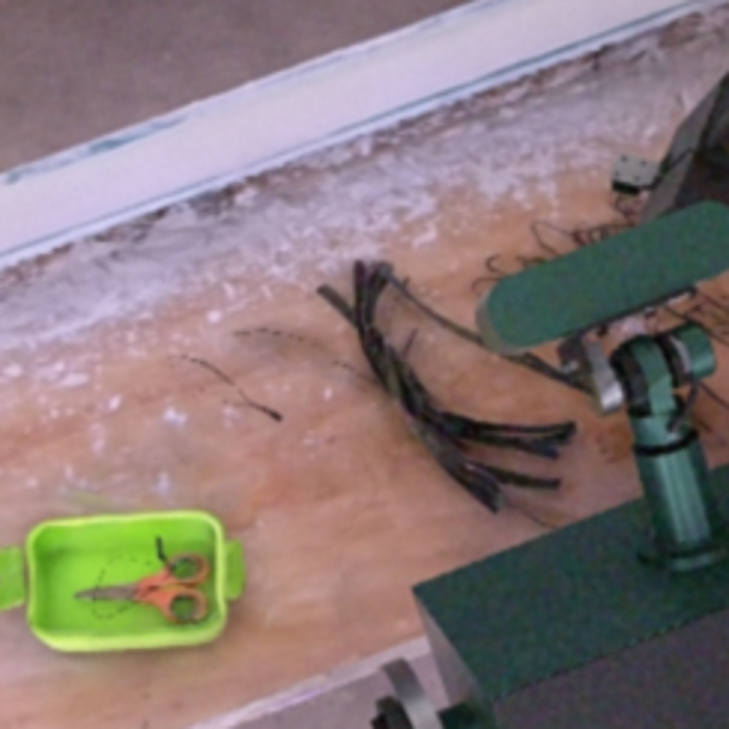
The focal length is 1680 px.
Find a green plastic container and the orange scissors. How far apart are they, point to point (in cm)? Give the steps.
Green plastic container: pixel (79, 557), depth ≈ 145.5 cm
Orange scissors: pixel (171, 587), depth ≈ 142.4 cm
Gap in the image plane ≈ 8.4 cm
Depth gap = 145.5 − 142.4 = 3.1 cm
Straight-line distance = √(gap in the image plane² + depth gap²) = √(8.4² + 3.1²) = 9.0 cm
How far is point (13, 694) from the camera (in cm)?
140.0
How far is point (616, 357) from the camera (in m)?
0.961
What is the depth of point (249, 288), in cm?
158.0
